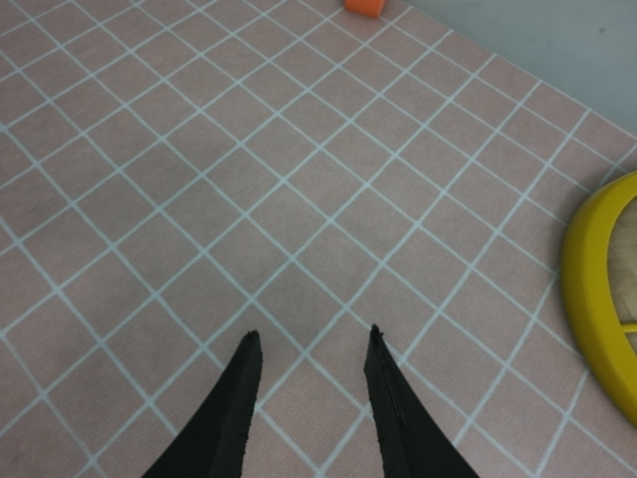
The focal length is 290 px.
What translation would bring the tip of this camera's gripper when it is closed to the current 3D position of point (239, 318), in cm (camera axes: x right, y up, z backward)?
(-4.9, -0.4, -5.9)

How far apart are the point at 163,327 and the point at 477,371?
0.196 meters

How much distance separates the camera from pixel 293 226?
205mm

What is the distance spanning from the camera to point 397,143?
0.232 m

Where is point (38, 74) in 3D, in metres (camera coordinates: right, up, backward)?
(-0.235, 0.138, -0.243)

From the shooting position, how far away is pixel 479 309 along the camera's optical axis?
0.190m

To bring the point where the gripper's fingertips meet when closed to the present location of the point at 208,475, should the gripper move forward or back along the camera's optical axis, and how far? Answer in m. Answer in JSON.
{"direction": "back", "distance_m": 0.052}

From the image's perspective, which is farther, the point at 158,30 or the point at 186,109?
the point at 158,30

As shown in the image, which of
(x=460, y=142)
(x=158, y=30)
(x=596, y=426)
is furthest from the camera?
(x=158, y=30)

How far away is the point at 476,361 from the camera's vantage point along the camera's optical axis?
0.179m

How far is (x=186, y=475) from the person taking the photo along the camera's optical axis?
70 millimetres

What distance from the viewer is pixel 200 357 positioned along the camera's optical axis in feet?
0.572

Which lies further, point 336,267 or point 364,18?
point 364,18

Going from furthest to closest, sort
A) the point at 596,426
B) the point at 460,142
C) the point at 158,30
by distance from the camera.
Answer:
the point at 158,30 > the point at 460,142 > the point at 596,426

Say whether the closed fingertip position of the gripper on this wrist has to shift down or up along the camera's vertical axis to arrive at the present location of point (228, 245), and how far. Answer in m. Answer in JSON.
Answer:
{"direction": "up", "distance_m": 0.041}

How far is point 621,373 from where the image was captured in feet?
0.540

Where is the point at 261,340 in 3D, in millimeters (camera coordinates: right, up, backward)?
(-35, -63, -179)

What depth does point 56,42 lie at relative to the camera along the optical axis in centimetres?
25.6

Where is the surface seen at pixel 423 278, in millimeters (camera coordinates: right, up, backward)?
(71, -27, -196)

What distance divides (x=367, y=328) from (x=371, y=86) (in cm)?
20.2

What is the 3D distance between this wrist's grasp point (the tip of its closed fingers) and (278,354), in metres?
0.063

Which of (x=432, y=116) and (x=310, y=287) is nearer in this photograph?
(x=310, y=287)

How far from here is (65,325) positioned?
17.7 cm

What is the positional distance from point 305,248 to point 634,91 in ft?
0.995

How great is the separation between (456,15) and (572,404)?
34.0cm

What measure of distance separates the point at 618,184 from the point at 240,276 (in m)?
0.275

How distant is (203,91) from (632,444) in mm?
376
